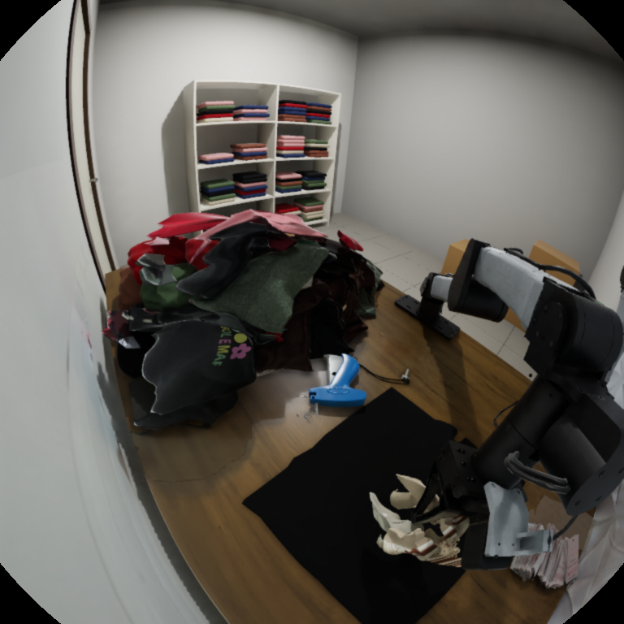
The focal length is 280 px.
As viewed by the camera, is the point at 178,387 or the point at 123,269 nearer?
the point at 178,387

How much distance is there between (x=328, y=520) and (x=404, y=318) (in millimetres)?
541

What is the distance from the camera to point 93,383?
0.42 meters

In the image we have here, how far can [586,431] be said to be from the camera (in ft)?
0.34

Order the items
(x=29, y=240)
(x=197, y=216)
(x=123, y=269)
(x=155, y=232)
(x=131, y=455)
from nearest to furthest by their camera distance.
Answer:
(x=29, y=240)
(x=131, y=455)
(x=155, y=232)
(x=197, y=216)
(x=123, y=269)

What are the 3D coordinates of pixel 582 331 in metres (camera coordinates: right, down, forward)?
(0.187, 0.013, 0.125)

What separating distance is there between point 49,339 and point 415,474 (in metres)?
0.61

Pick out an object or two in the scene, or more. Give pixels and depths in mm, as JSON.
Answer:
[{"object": "cream printed cloth", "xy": [396, 542], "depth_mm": 209}, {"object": "blue tagging gun", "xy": [331, 394], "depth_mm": 489}, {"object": "pink garment", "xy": [283, 223], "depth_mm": 518}, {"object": "black printed garment", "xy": [215, 363], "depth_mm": 383}]

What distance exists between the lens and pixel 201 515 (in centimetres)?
30.9

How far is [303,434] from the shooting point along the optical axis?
444 millimetres

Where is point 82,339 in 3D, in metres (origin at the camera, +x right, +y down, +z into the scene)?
(-0.490, 0.058, 0.445)

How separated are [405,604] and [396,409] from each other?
1.159ft

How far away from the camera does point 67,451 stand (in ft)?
0.66

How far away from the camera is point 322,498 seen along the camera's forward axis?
0.35m

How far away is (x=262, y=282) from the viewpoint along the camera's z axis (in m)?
0.47

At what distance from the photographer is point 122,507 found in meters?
0.26

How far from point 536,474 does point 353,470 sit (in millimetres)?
324
